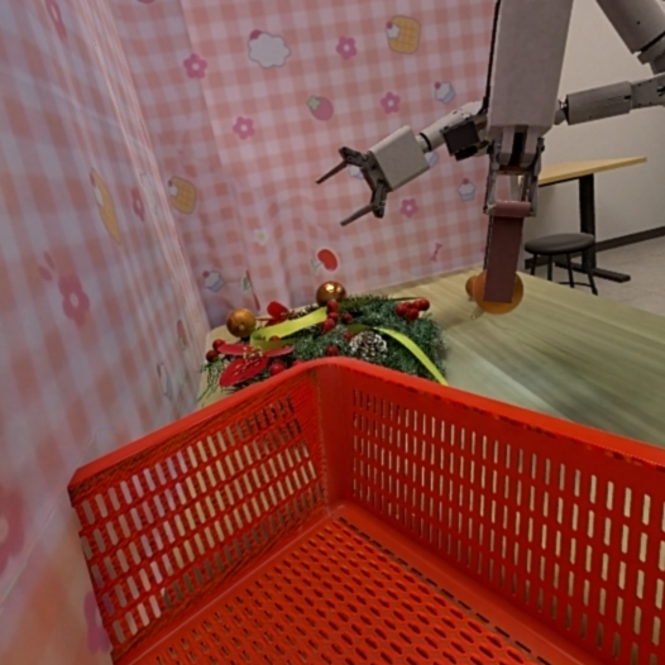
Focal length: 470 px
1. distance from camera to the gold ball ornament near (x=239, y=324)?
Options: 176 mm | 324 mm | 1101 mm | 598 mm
598 mm
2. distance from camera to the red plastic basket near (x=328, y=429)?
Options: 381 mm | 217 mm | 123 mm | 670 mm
381 mm
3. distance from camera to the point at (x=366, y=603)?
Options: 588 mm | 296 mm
296 mm
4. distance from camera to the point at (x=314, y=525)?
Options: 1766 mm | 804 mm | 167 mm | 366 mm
366 mm
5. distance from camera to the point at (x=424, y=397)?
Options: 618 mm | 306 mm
306 mm
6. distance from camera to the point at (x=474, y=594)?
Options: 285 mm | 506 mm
285 mm
